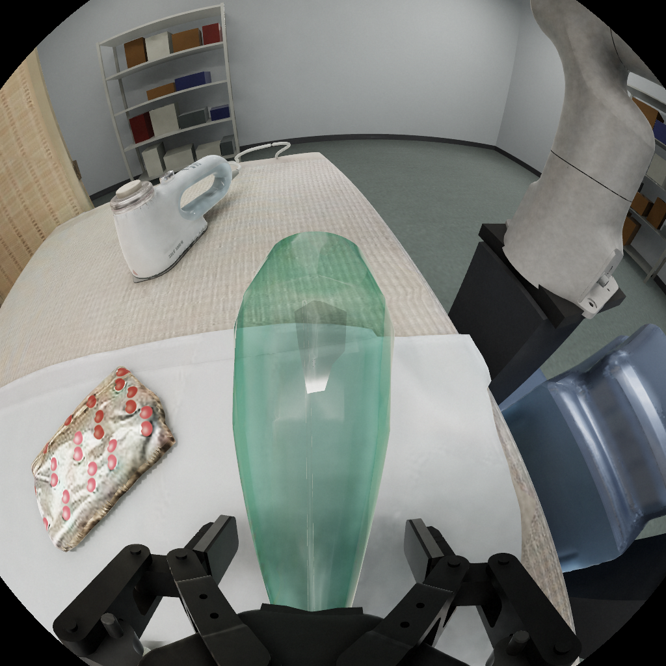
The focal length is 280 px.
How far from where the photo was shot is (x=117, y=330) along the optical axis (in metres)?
0.236

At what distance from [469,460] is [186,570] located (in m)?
0.177

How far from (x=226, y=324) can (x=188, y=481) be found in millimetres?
137

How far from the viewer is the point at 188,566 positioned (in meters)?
0.068

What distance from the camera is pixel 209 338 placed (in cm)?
22.8

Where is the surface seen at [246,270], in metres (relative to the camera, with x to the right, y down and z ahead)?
(-0.091, -0.066, 0.285)

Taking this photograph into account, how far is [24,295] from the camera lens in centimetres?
28.0

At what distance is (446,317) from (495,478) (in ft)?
0.484

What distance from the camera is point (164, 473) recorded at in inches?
6.20

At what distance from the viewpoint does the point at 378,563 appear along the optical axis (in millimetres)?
129

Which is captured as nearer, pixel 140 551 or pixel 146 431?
pixel 140 551

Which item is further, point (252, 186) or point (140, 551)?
point (252, 186)

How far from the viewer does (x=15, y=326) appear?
0.239 m

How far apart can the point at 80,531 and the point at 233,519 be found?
0.139 m

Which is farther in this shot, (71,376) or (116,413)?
(71,376)

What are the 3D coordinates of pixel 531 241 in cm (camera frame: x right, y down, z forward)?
(22.1, -10.2, 25.3)

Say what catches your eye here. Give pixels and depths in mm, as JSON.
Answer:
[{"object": "translucent green container", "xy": [333, 415], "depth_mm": 110}, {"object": "white garment steamer", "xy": [162, 223], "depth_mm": 259}, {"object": "silver foil packet", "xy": [106, 430], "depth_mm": 155}]

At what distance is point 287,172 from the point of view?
456 millimetres
